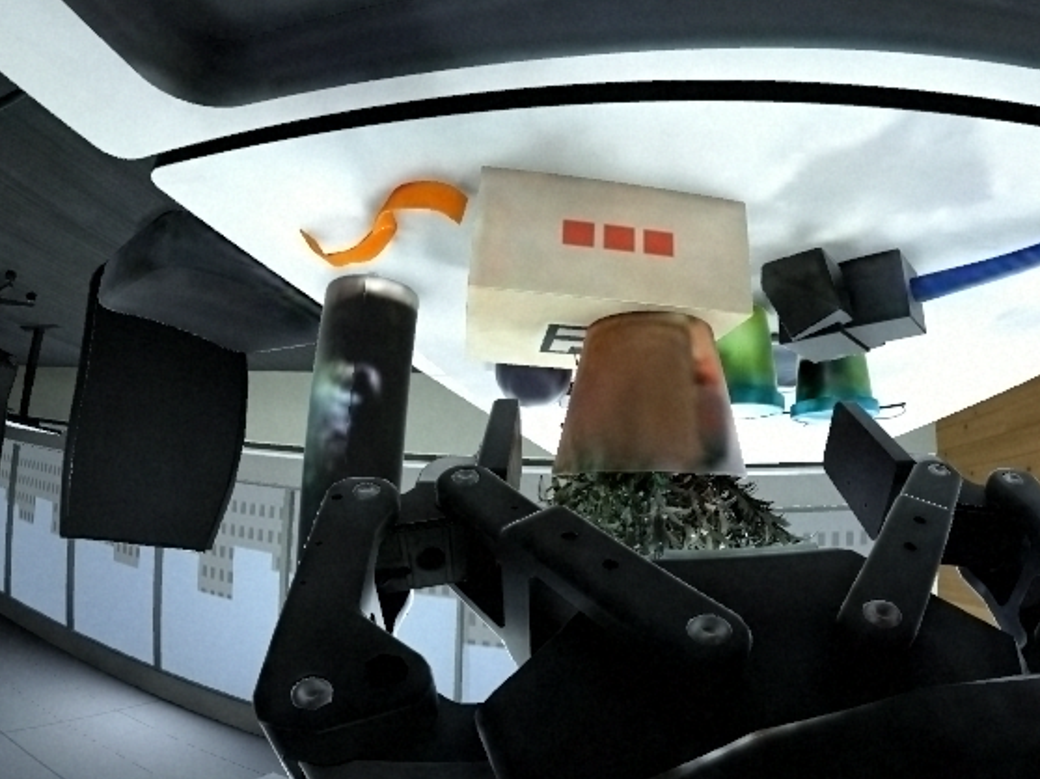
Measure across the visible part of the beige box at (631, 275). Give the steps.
Physical size ≈ 13.0 cm
Edge pixels: (469, 262), (750, 286)
Size in the image = √((750 - 469)² + (286 - 262)²) = 282 px
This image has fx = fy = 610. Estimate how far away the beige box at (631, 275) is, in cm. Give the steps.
Distance = focal length · physical size / size in the image = 610 · 13.0 / 282 = 28.1 cm
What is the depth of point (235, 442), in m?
1.366
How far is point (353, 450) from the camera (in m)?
0.364
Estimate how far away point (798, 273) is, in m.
0.338
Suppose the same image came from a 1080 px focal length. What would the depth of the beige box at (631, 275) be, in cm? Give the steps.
Distance = focal length · physical size / size in the image = 1080 · 13.0 / 282 = 49.8 cm
